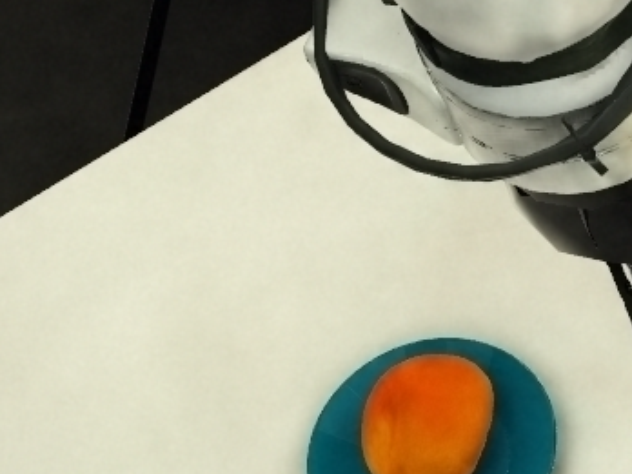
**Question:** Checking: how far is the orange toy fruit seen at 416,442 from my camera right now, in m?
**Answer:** Approximately 1.92 m

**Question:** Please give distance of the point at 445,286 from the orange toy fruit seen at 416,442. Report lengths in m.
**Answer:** Approximately 0.10 m

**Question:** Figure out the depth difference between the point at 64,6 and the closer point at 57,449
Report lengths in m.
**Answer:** Approximately 1.10 m

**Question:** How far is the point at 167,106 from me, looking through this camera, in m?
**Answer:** Approximately 3.06 m

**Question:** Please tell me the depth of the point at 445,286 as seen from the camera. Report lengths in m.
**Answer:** Approximately 2.01 m

